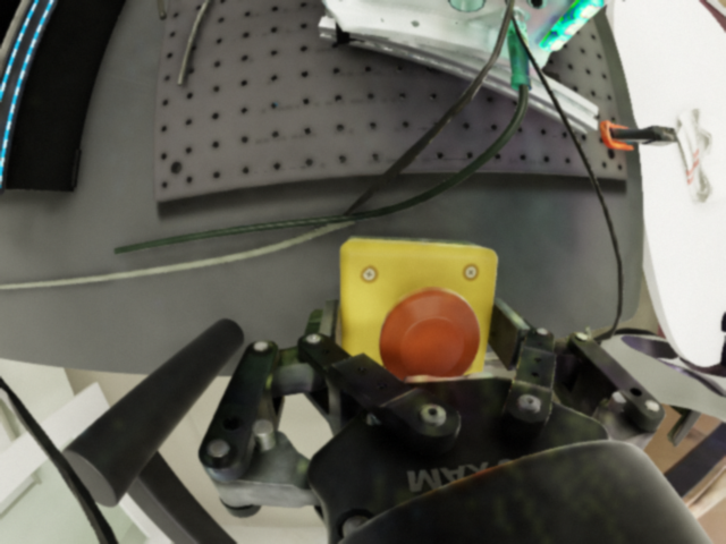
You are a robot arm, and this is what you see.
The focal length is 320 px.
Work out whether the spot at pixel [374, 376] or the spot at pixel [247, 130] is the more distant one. spot at pixel [247, 130]
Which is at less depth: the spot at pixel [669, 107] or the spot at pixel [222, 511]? spot at pixel [669, 107]
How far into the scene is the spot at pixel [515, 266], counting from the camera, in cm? 25.9
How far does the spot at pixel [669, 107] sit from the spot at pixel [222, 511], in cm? 218.7
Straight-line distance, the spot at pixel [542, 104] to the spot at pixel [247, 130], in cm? 24.5
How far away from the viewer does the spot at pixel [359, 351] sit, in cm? 14.4
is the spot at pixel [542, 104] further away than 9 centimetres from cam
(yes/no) yes
